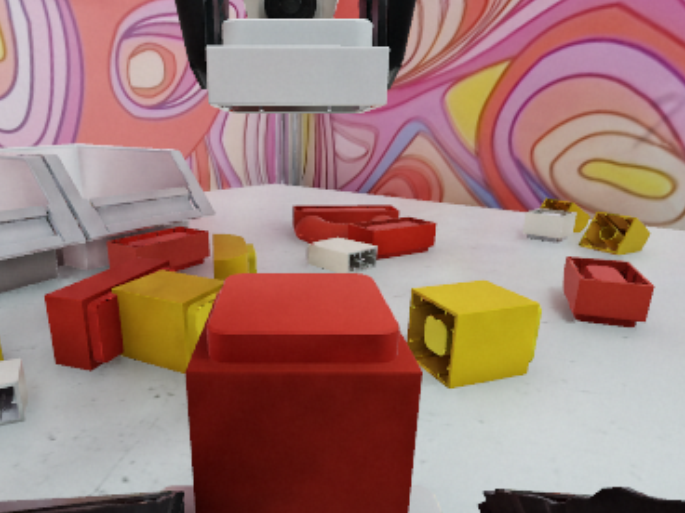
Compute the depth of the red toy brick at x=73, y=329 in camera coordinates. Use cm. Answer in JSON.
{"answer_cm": 18.5}
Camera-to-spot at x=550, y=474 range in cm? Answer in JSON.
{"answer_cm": 14.8}
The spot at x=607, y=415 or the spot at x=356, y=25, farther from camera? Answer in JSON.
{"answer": "spot at x=607, y=415"}
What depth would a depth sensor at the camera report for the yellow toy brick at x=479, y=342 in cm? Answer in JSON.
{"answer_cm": 19.2}
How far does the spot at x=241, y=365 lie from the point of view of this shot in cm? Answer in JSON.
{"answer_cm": 6.4}
